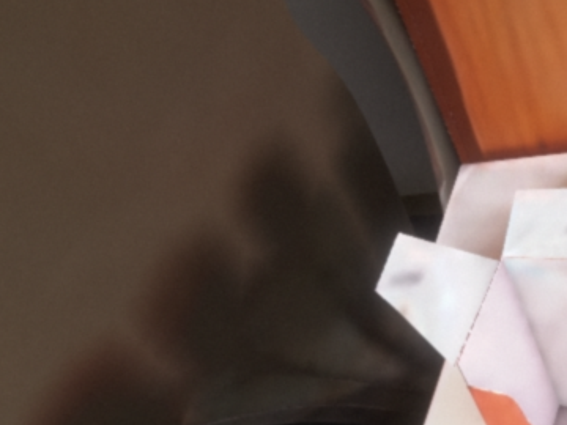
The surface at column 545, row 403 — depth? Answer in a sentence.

The distance between the lens and the surface at column 545, row 403 is 68.8 centimetres.

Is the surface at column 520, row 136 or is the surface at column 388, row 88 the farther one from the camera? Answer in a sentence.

As for the surface at column 520, row 136 and the surface at column 388, row 88, the farther away is the surface at column 388, row 88.

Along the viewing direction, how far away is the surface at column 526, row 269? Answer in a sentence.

The distance from the camera to the surface at column 526, row 269 is 60.1 centimetres.

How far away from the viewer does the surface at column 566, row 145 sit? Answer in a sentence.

Judging by eye, the surface at column 566, row 145 is 87.2 centimetres from the camera.

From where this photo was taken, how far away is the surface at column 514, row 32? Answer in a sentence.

The camera sees the surface at column 514, row 32 at a depth of 79.8 centimetres.

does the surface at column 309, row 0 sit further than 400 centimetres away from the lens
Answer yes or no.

No

